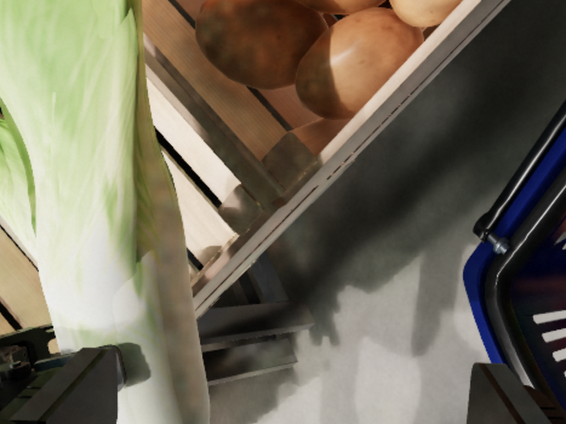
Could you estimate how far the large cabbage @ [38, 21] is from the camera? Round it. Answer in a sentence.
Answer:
Seen from the camera, the large cabbage @ [38, 21] lies at a depth of 28 centimeters.
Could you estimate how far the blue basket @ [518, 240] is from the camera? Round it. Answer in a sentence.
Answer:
Seen from the camera, the blue basket @ [518, 240] lies at a depth of 42 centimeters.
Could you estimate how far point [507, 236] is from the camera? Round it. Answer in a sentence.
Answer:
Seen from the camera, point [507, 236] lies at a depth of 43 centimeters.
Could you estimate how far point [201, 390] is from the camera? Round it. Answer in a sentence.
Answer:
Seen from the camera, point [201, 390] lies at a depth of 31 centimeters.
